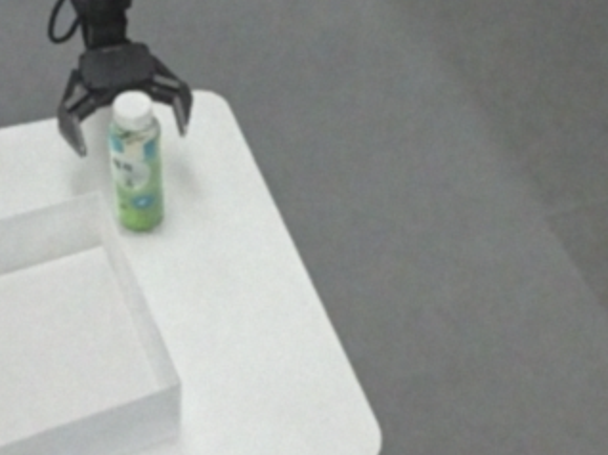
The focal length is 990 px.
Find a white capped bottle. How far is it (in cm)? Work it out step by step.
Location: (150, 211)
Opposite edges: (112, 174), (164, 170)
Apparent size = √((164 − 112)² + (174 − 170)²) = 52 px
True size ≈ 5.6 cm
Depth = focal length × true size ÷ apparent size = 990 × 5.6 ÷ 52 = 106.6 cm
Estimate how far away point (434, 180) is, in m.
2.338
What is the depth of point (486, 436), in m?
1.881
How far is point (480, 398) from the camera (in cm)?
193.8
